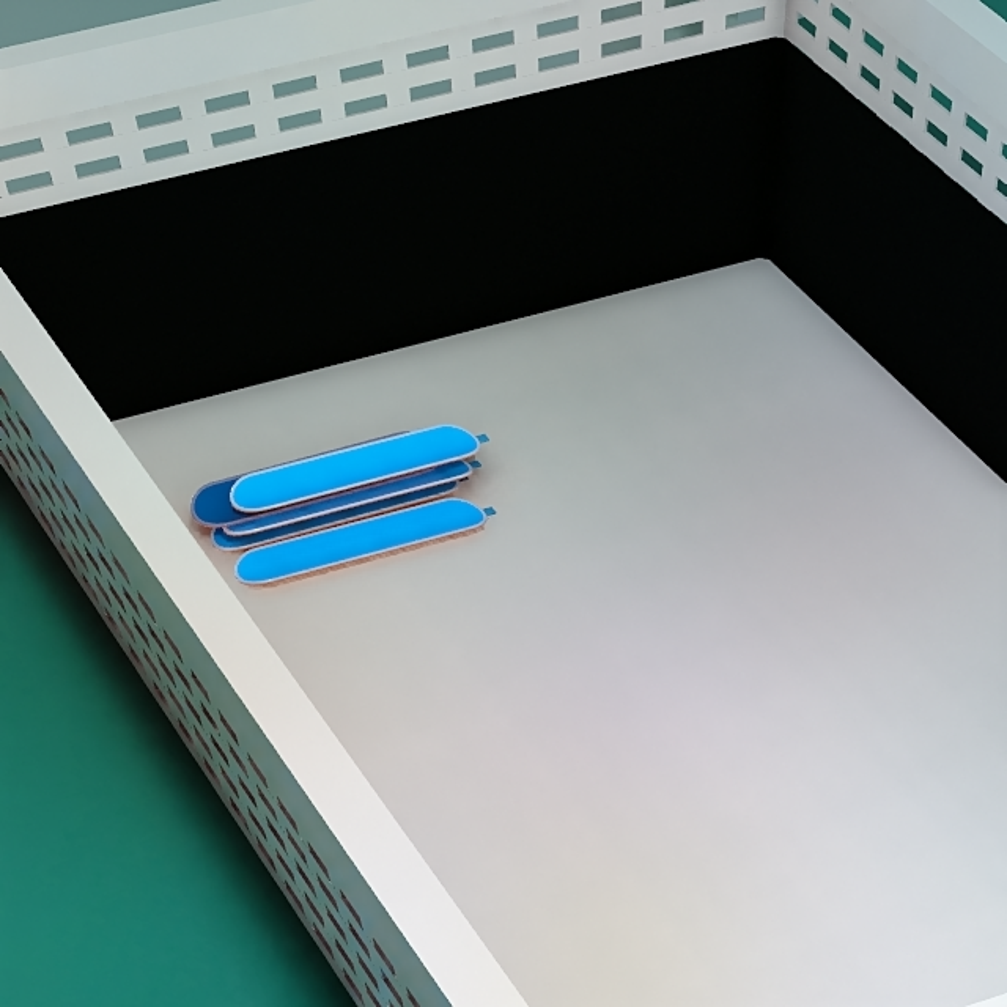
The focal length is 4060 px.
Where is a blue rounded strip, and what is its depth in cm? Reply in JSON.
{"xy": [315, 477], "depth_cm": 94.7}
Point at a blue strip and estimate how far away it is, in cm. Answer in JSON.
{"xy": [383, 535], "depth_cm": 94.3}
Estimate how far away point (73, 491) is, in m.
0.888
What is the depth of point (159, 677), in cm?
88.1
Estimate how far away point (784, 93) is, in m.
1.033
